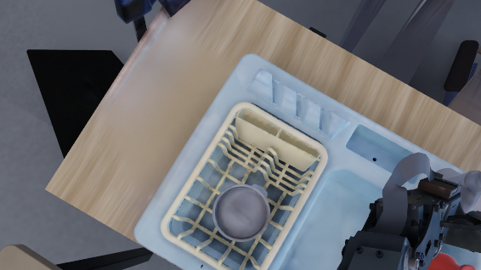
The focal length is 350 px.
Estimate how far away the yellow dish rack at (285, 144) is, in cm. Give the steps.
Physical size ~ 18.4 cm
Opposite edges: (204, 261), (287, 124)
Apparent size = sqrt((287 - 204)**2 + (261 - 124)**2) = 160 px
Depth = focal length * physical size / apparent size = 350 * 18.4 / 160 = 40.2 cm
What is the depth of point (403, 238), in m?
0.21
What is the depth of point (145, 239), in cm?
39.8
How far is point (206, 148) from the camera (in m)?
0.41
